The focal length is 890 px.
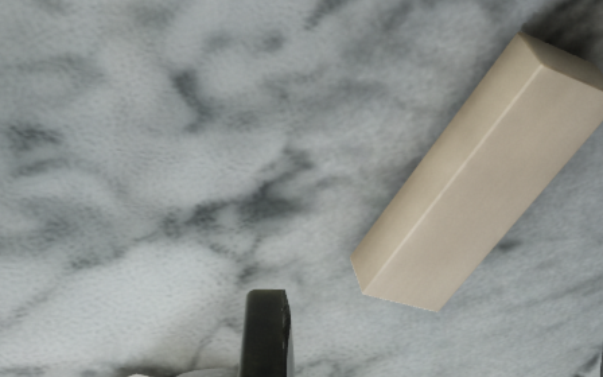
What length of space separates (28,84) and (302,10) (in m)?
0.059

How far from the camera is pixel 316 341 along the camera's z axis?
0.260 meters

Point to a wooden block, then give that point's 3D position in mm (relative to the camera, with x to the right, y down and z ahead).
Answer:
(493, 173), at (45, -4, 209)

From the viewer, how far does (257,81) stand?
0.196 m

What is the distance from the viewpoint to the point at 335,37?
0.192 meters

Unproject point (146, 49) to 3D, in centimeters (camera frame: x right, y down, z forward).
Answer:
(-3.2, -2.9, 18.5)

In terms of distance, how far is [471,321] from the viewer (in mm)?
269

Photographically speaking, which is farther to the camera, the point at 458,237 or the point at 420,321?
the point at 420,321

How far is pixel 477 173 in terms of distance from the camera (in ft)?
0.681

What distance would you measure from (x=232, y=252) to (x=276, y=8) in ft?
0.231

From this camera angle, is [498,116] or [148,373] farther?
[148,373]

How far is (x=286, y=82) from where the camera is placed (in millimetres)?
197

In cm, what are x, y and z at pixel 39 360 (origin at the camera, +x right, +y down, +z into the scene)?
(-7.1, 4.7, 24.0)

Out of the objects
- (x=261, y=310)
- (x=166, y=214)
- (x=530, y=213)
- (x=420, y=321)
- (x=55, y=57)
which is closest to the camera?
(x=261, y=310)

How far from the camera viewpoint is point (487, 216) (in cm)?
21.8

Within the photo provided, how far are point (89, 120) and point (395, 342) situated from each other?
0.401ft

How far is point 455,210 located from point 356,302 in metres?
0.051

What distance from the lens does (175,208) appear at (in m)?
0.215
